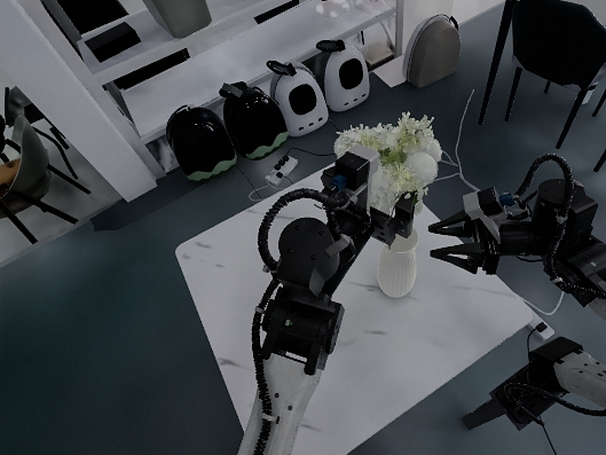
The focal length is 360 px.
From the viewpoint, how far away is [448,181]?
200.7 cm

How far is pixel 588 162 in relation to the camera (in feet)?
6.252

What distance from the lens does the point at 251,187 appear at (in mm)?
2261

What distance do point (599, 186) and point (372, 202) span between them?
77.87 inches

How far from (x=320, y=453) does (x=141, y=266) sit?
1629 mm

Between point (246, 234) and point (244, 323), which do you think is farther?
point (246, 234)

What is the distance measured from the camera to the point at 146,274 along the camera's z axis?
2.050 m

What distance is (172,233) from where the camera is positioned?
2.177 metres

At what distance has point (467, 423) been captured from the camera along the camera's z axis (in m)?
1.339

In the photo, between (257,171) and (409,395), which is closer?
(409,395)

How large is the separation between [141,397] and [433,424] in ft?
4.114

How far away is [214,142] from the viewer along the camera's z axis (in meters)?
2.149

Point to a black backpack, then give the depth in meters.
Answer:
(191, 132), 2.075 meters

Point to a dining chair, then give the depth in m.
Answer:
[553,32], 1.502 m

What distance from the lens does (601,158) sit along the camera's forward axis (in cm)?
179.3

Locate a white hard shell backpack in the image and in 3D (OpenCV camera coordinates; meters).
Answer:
(307, 115), at (0.030, -0.729, 2.312)

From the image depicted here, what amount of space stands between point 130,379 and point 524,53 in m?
2.474

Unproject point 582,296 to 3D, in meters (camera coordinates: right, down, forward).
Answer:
(0.395, 0.096, 0.508)

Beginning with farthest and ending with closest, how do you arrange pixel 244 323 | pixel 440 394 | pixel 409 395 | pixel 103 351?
pixel 103 351
pixel 440 394
pixel 244 323
pixel 409 395

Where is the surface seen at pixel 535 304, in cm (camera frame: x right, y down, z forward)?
(101.3, 33.2, 157.4)
